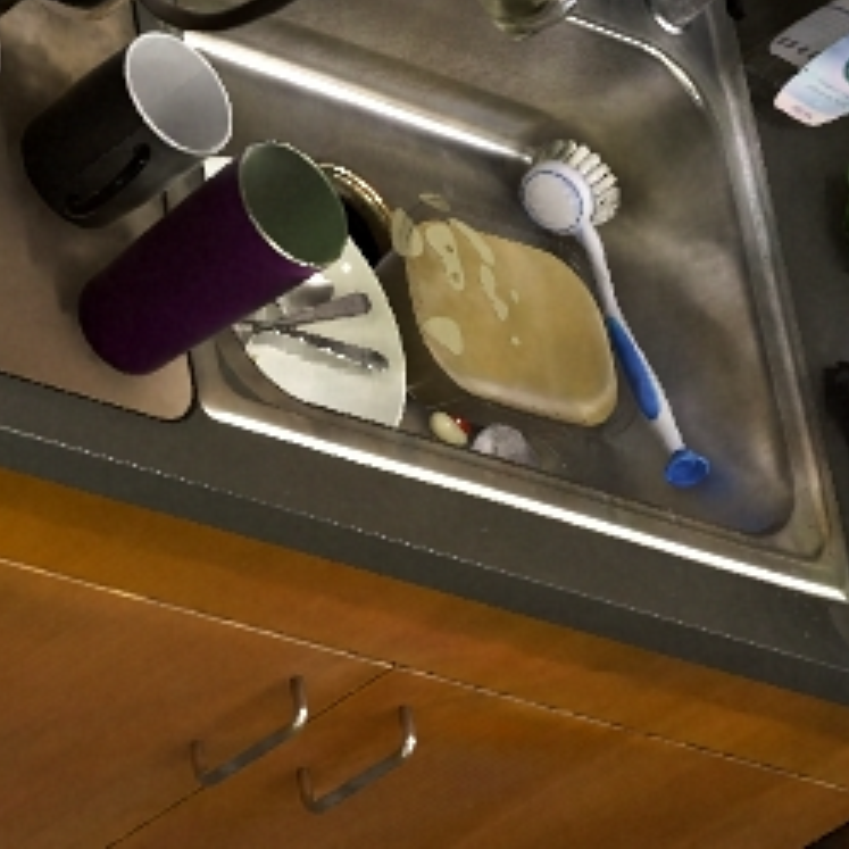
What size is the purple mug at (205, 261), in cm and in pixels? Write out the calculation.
Actual span ≈ 16.8 cm
Edge pixels: (87, 340), (327, 181)
Span in pixels = √((327 - 87)² + (340 - 181)²) = 288 px
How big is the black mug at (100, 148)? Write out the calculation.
Actual span ≈ 12.6 cm
Edge pixels: (38, 194), (214, 68)
Span in pixels = √((214 - 38)² + (194 - 68)²) = 216 px
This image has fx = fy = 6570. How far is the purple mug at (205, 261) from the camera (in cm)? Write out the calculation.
Distance = focal length × actual span / span in pixels = 6570 × 16.8 / 288 = 383.2 cm
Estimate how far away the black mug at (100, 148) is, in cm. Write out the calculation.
Distance = focal length × actual span / span in pixels = 6570 × 12.6 / 216 = 383.2 cm
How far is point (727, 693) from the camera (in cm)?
421.8
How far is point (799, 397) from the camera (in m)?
4.255
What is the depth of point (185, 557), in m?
3.943
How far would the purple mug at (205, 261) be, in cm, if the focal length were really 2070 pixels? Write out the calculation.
Distance = focal length × actual span / span in pixels = 2070 × 16.8 / 288 = 120.8 cm
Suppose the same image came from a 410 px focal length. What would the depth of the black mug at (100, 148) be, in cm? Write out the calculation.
Distance = focal length × actual span / span in pixels = 410 × 12.6 / 216 = 23.9 cm
